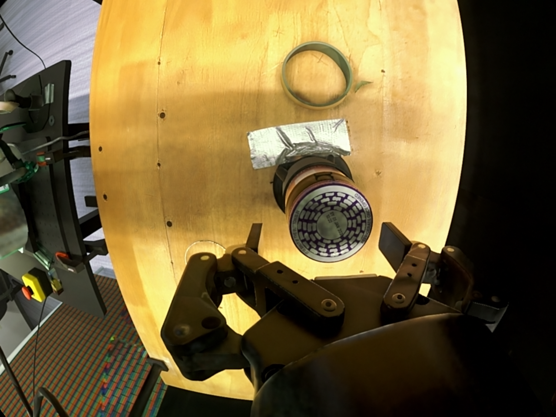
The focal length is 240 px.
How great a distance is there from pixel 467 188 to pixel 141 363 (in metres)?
1.343

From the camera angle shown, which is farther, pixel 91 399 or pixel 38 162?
pixel 91 399

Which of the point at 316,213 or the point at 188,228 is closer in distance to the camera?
the point at 316,213

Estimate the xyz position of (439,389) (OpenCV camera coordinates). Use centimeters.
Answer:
(2.6, 2.9, 2.3)

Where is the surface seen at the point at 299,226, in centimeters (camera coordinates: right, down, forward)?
(1.6, 1.4, 17.7)

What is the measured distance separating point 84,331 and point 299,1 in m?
1.511

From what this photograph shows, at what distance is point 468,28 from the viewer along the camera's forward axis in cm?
39.5

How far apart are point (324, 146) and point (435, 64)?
0.214m

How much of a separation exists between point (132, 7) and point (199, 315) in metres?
0.430

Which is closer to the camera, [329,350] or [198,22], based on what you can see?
[329,350]

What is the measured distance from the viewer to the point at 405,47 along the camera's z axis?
0.776 feet

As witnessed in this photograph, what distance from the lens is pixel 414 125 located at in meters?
0.271

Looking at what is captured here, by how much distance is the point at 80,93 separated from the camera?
1028 mm

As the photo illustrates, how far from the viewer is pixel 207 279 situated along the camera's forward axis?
0.097m

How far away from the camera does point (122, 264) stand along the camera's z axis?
1.187ft

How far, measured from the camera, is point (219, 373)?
45.0 centimetres

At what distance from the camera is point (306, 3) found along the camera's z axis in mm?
226
